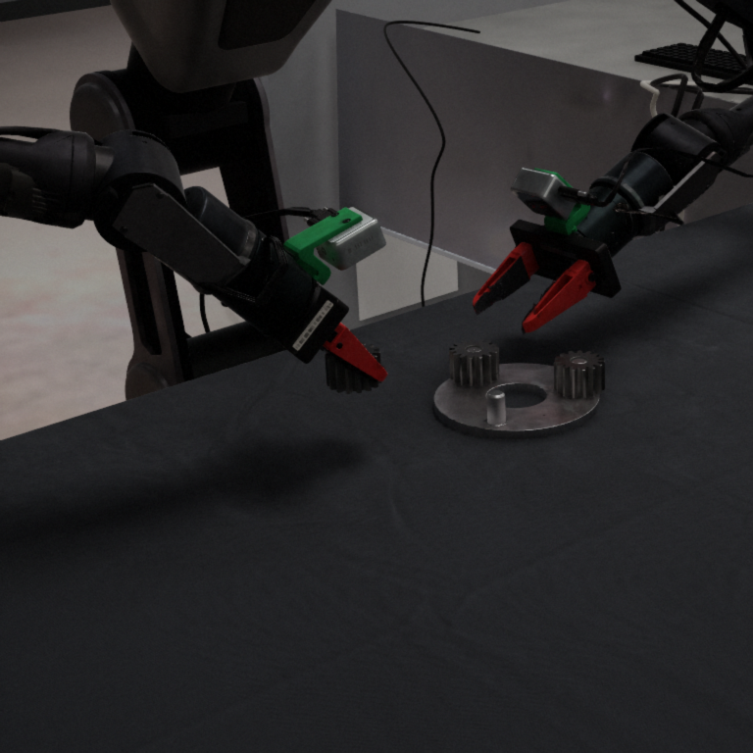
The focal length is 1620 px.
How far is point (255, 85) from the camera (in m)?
1.731
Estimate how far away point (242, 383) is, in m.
1.400
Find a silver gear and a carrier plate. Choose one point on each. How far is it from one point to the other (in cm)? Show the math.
Silver gear: pixel (577, 383), depth ≈ 133.0 cm
Carrier plate: pixel (478, 419), depth ≈ 130.1 cm
Difference across the image ≈ 8.5 cm
Depth difference = 133.0 - 130.1 = 2.9 cm
Distance = √(difference across the image² + depth difference²) = √(8.5² + 2.9²) = 9.0 cm
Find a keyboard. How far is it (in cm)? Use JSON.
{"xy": [685, 52], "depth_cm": 310.4}
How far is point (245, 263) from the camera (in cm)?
112.0
